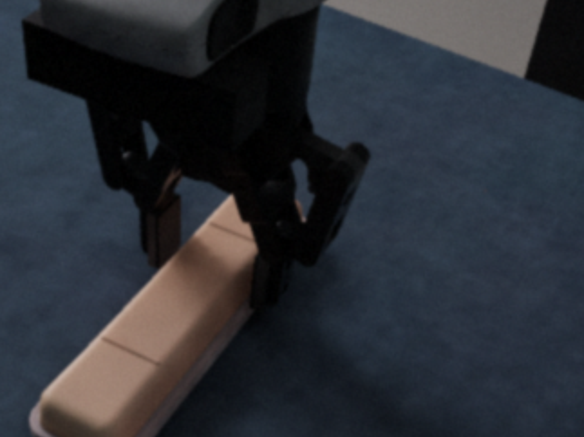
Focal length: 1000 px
**Question:** Compare the depth of the spot at pixel (409, 76) and the spot at pixel (317, 353); which is closer to the camera? Return JSON.
**Answer:** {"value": "spot at pixel (317, 353)"}

**Question:** Compare the depth of the beige long case at (132, 385) and the spot at pixel (570, 295); which is closer to the camera? Return JSON.
**Answer:** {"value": "beige long case at (132, 385)"}

**Question:** Compare the depth of the spot at pixel (422, 176) and the spot at pixel (223, 138); which is closer to the camera? Return JSON.
**Answer:** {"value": "spot at pixel (223, 138)"}

